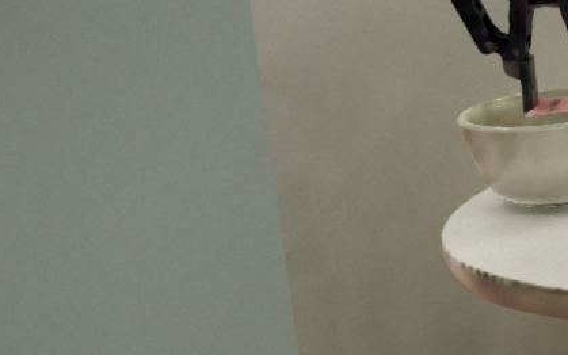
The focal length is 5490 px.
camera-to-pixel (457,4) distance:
3.76 m
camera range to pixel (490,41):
3.77 m
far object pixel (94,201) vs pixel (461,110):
pixel (461,110)
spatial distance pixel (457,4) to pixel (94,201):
1.34 m
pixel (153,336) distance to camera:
2.48 m
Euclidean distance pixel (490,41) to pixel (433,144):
1.18 m
